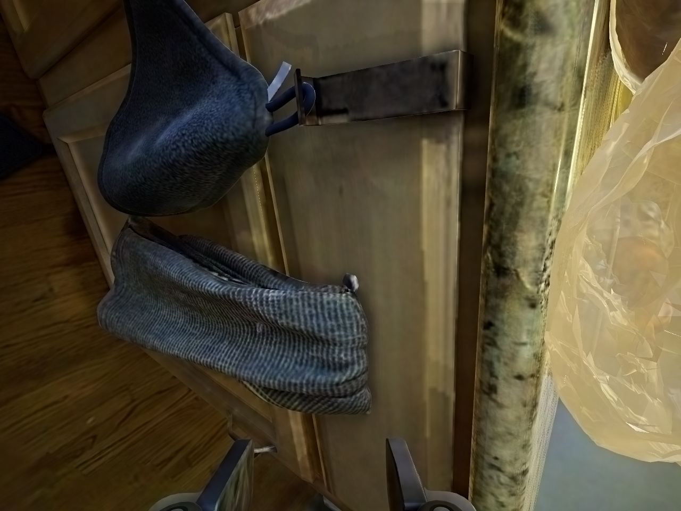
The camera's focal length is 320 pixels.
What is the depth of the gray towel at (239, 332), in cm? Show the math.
True size ≈ 9.1 cm
Endpoints: (225, 374), (262, 264)
Size in pixels = √((262 - 225)² + (374 - 264)²) = 116 px
Distance = focal length · true size / size in pixels = 320 · 9.1 / 116 = 25.1 cm
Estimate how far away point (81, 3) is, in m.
0.33
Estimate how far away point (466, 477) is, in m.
0.24
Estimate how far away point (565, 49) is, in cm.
10.7
